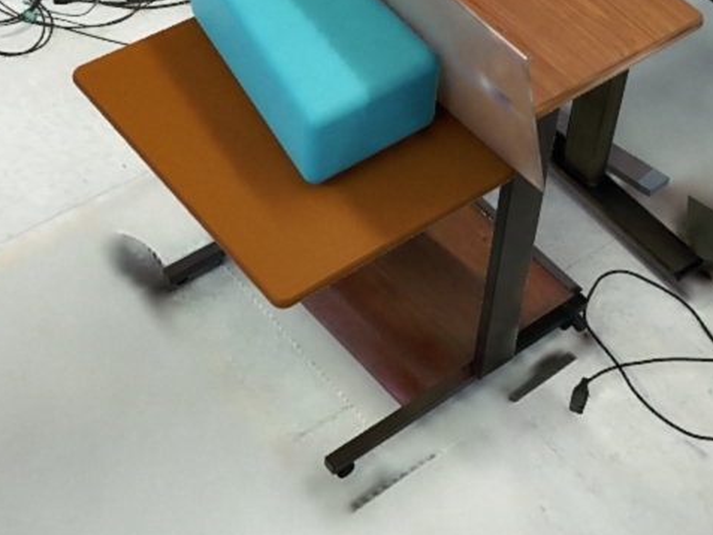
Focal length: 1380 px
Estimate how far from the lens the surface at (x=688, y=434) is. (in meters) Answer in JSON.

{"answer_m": 2.36}

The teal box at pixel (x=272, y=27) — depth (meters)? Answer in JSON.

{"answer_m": 1.86}

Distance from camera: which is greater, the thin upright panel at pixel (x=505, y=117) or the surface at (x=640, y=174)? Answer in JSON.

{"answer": "surface at (x=640, y=174)"}

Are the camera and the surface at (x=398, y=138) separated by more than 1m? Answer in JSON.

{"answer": true}

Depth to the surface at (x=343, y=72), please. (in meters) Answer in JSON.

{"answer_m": 1.82}

